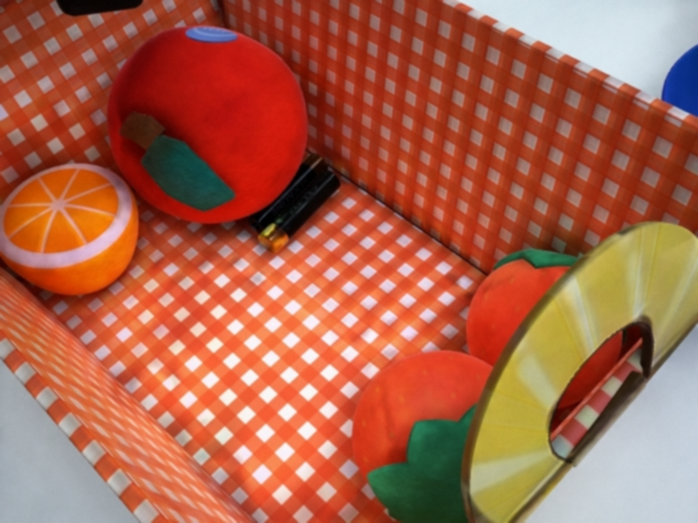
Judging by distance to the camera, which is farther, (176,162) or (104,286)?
(104,286)

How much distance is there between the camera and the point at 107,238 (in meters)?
0.310

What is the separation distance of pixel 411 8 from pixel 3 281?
178 mm

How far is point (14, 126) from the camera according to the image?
12.85 inches

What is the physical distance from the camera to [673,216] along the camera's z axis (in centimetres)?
24.6

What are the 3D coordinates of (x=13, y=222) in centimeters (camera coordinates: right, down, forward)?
(-12.9, -1.5, 31.5)

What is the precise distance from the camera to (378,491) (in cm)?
23.1

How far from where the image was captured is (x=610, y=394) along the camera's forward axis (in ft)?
0.604

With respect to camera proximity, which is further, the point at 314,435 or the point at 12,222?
the point at 12,222

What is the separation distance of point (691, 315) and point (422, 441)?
7.6 cm

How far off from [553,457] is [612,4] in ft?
1.018

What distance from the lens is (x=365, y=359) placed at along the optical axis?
30.7 cm

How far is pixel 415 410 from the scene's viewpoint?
0.228 meters

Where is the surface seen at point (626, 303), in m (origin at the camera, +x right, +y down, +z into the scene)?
(0.059, 0.009, 0.174)

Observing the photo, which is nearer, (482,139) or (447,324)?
(482,139)

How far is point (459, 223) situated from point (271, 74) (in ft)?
0.302

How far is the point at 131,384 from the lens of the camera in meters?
0.313
